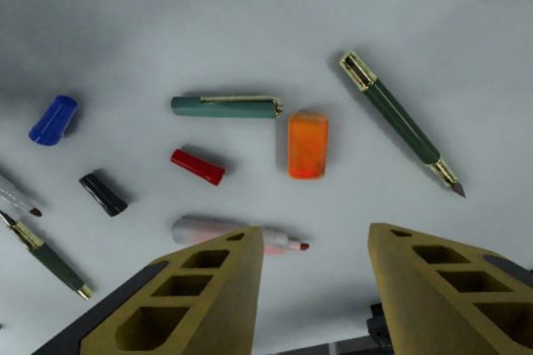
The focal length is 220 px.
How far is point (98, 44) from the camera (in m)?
0.122
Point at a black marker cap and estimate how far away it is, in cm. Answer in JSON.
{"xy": [94, 186], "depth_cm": 16.4}
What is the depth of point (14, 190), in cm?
17.3
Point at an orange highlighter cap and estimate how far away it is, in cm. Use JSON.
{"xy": [313, 125], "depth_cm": 13.0}
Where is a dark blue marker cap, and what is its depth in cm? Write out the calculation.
Location: (46, 123)
Opposite edges: (39, 143), (70, 97)
Apparent size = √((70 − 39)² + (143 − 97)²) = 55 px
Real size ≈ 3.6 cm
Distance = focal length × real size / apparent size = 220 × 3.6 / 55 = 14.4 cm
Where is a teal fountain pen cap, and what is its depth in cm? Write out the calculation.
Location: (198, 105)
Opposite edges: (171, 106), (282, 106)
Apparent size = 282 − 171 = 111 px
Real size ≈ 6.4 cm
Distance = focal length × real size / apparent size = 220 × 6.4 / 111 = 12.7 cm
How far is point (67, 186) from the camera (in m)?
0.177
